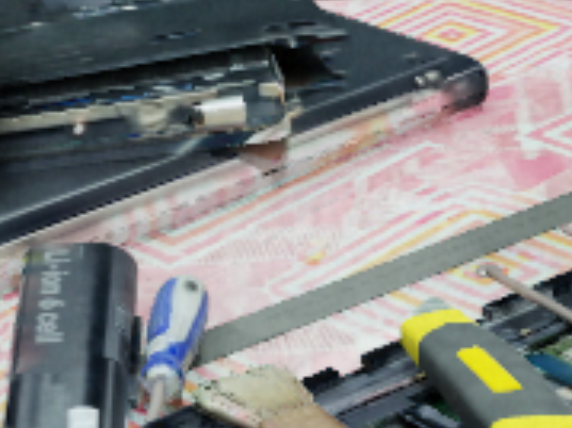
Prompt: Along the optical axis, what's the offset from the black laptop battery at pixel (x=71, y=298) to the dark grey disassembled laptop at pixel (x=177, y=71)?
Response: 178 mm.

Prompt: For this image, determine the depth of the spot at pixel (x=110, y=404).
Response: 944 mm.

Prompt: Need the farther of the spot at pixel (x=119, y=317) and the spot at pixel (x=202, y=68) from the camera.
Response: The spot at pixel (x=202, y=68).

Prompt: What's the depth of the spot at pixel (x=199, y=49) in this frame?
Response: 1185 mm.

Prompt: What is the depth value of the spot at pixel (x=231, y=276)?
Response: 1086 mm.

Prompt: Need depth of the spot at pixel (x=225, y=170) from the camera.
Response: 1151 mm.

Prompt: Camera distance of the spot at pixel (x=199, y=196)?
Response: 1145 mm.

